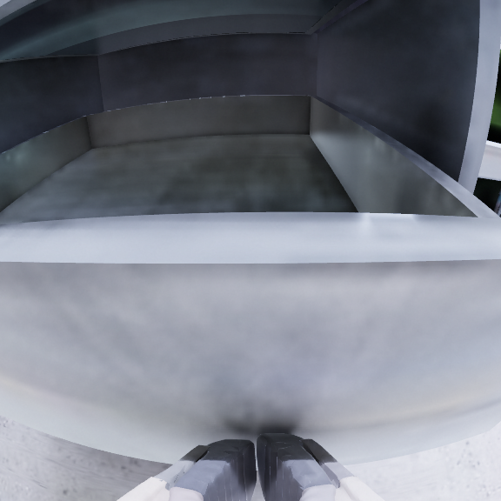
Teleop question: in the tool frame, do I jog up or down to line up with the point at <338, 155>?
Up.
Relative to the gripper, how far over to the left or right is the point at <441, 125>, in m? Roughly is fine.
Right 0.13 m.
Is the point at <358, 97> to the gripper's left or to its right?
Right.
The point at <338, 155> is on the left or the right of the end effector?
Right.
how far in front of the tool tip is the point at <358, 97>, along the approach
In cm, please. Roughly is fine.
22 cm.
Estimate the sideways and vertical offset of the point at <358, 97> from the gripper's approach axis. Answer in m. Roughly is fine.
Right 0.13 m, then up 0.31 m.
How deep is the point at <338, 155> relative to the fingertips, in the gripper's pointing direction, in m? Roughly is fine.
0.23 m.
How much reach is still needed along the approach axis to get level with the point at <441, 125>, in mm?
55 mm.
